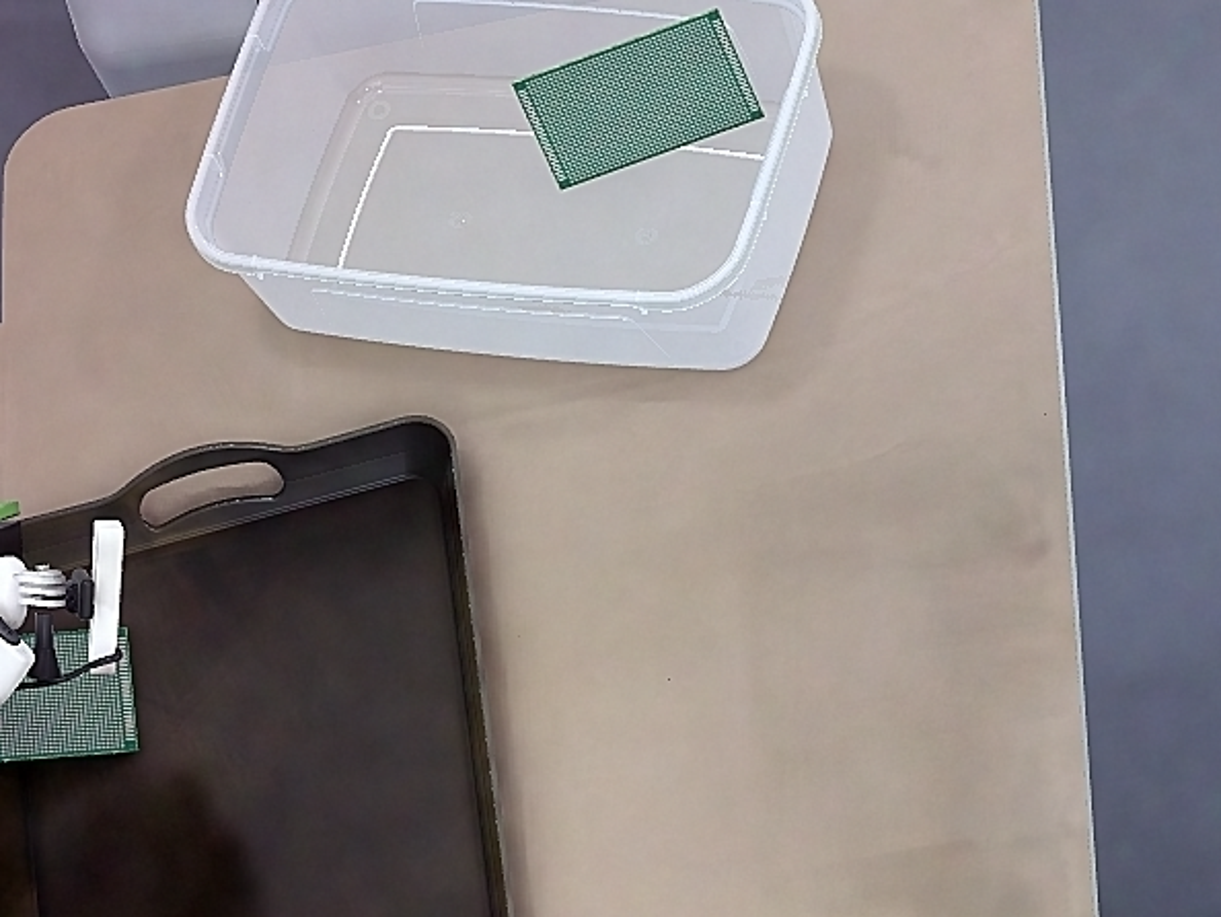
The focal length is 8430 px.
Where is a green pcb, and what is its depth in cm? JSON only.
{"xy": [632, 89], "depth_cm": 462.0}
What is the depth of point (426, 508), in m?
4.569
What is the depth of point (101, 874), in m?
4.496
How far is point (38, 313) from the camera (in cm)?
471.1
